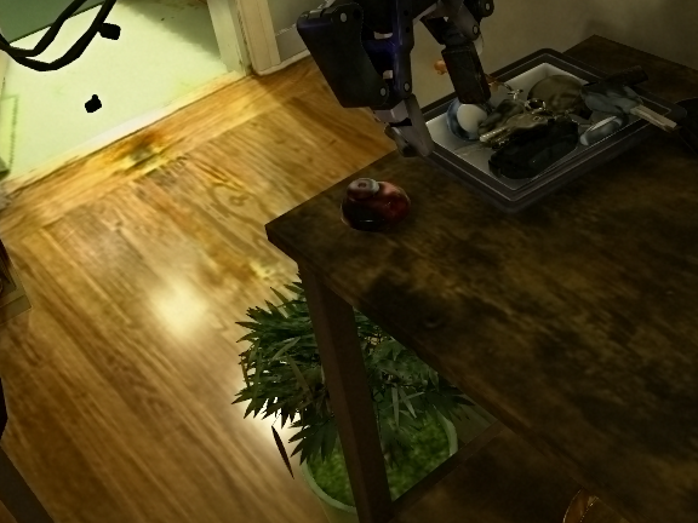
Operator: What is the distance between the camera and the small potted plant at (x=298, y=344)? Answer in centimetres. Roughly is fine. Don't use digits.
Robot: one hundred two centimetres
Operator: Check: the small red ornament at (x=364, y=194) nearer than 120 centimetres to camera? Answer yes or no.
Robot: yes
Operator: depth of point (x=187, y=200)
Answer in centimetres. Roughly is fine. Don't use digits.
Robot: two hundred two centimetres
